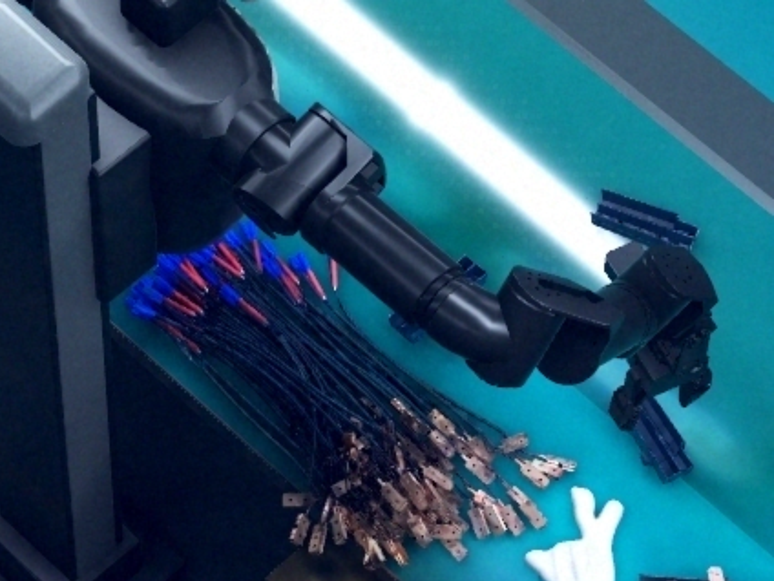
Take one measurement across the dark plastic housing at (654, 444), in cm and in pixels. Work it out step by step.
True span ≈ 5.4 cm
Endpoints: (640, 454), (677, 429)
Span in the image = √((677 − 640)² + (454 − 429)²) = 45 px
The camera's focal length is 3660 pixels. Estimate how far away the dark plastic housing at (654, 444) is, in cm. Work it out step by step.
Depth = focal length × true span / span in the image = 3660 × 5.4 / 45 = 439.2 cm
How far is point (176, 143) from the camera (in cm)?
403.4
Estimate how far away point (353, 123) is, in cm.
471.7
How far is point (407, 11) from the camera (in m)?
4.80
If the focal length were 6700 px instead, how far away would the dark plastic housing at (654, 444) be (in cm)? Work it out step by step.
Depth = focal length × true span / span in the image = 6700 × 5.4 / 45 = 804.0 cm
